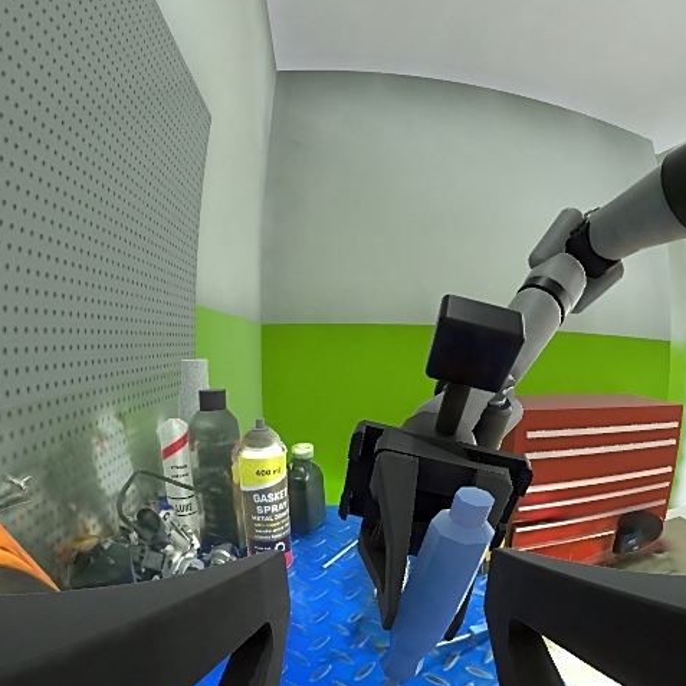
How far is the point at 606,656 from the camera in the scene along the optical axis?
0.077 feet

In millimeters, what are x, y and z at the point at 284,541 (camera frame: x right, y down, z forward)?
(-81, 255, 472)

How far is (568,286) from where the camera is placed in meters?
0.40

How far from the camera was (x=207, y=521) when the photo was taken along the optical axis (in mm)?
503

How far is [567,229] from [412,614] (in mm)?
469

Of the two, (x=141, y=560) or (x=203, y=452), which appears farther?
(x=203, y=452)

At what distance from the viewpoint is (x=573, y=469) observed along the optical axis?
146.9 centimetres

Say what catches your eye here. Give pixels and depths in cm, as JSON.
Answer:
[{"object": "blue screwdriver", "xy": [446, 537], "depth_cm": 10.6}]

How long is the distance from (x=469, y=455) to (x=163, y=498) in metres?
0.57

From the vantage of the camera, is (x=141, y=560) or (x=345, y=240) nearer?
(x=141, y=560)

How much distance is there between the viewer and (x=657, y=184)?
10.51 inches

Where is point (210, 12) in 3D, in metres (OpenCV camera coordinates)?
(-0.356, -0.874, 0.767)

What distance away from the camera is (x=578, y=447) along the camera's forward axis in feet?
4.82

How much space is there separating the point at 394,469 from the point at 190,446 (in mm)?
417

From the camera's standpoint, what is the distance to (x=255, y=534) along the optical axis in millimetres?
461

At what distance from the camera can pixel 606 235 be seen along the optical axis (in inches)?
14.88

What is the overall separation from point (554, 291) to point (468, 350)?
0.28m

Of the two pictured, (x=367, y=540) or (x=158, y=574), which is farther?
(x=158, y=574)
